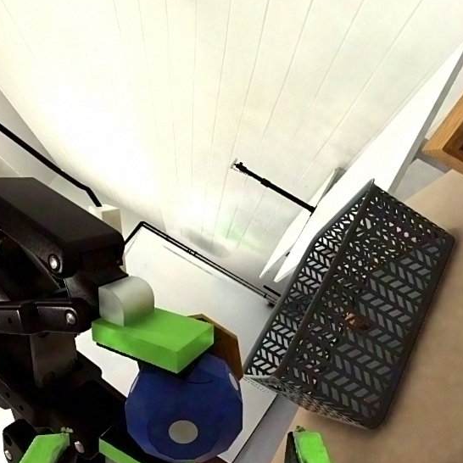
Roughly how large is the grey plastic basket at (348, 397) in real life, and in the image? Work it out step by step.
True size ≈ 29.6 cm
Opposite edges: (304, 408), (413, 209)
Apparent size = √((413 − 304)² + (408 − 209)²) = 227 px
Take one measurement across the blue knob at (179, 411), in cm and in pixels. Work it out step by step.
True size ≈ 3.8 cm
Opposite edges: (126, 422), (242, 399)
Apparent size = √((242 − 126)² + (422 − 399)²) = 118 px
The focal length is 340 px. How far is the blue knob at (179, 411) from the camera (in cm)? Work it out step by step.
Distance = focal length × true size / apparent size = 340 × 3.8 / 118 = 10.9 cm
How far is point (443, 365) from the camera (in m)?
0.34
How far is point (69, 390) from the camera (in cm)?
14.5
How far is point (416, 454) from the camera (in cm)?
30.7
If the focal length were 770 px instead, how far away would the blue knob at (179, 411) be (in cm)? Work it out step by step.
Distance = focal length × true size / apparent size = 770 × 3.8 / 118 = 24.8 cm
